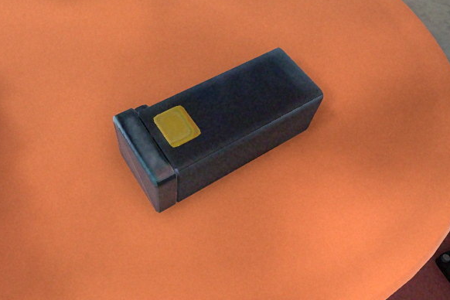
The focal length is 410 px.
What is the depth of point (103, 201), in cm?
14.1
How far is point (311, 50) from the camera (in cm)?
19.2
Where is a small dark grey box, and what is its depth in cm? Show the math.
Location: (203, 119)
Edges: (129, 168), (302, 70)
Span in pixels = sqrt((302 - 129)**2 + (168 - 70)**2) = 199 px
Physical span ~ 7.0 cm
Depth = focal length * physical span / span in pixels = 410 * 7.0 / 199 = 14.4 cm
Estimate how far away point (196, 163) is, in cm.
12.5
